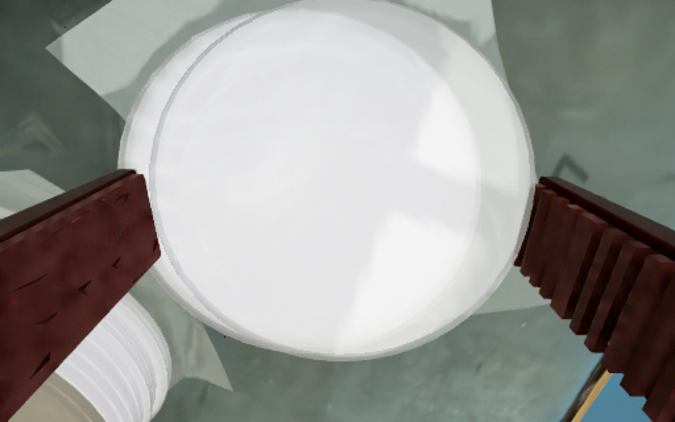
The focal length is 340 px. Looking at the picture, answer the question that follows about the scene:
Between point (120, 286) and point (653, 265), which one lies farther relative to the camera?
point (120, 286)

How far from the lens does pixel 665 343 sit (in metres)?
0.044

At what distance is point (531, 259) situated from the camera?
7.4 cm

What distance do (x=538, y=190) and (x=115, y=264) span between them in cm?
8.7

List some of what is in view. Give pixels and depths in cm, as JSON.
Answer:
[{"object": "round lid", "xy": [290, 232], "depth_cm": 7.6}]

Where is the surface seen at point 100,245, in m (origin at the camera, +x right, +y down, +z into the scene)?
(-0.042, 0.006, 0.060)

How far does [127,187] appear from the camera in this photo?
0.068 metres

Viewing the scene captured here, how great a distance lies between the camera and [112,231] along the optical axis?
0.063 meters

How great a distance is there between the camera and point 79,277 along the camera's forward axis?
2.18 inches

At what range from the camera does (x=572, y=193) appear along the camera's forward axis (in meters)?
0.065

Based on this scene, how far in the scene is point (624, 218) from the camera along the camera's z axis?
0.178 ft

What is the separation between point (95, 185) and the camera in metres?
0.064

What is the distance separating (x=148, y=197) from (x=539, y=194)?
3.40 inches

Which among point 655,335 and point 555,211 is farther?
point 555,211

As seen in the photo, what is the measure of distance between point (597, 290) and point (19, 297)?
0.086 meters

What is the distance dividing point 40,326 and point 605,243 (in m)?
0.086

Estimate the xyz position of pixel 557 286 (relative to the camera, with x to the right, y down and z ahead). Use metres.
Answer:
(0.042, 0.015, 0.065)
